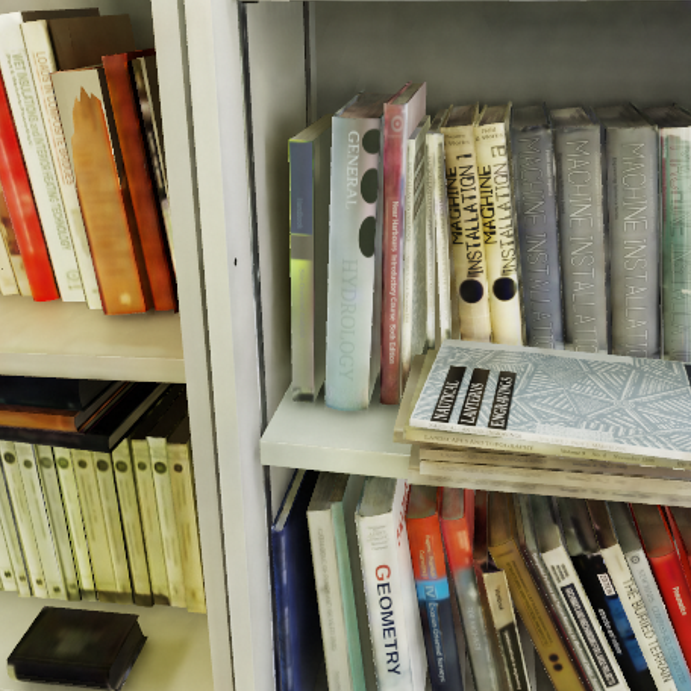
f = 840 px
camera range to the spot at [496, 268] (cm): 78
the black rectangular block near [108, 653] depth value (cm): 90
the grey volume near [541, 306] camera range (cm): 78
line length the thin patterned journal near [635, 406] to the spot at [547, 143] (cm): 24
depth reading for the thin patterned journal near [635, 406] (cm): 66
